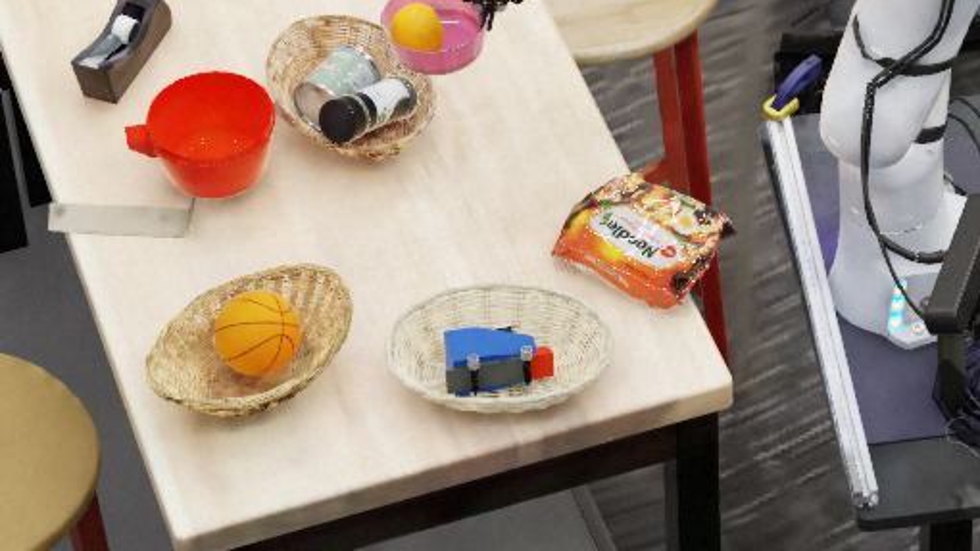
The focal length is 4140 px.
the red bowl at (212, 146) real width	0.14 m
true width of the orange toy basketball	0.09 m
distance the grey flat strip at (102, 215) to the pale oval basket at (419, 379)	0.43 m
Euclidean distance the brown wicker basket at (204, 396) to the orange toy basketball at (252, 333)	0.10 m
the pale oval basket at (419, 379) depth from viewpoint	4.29 m
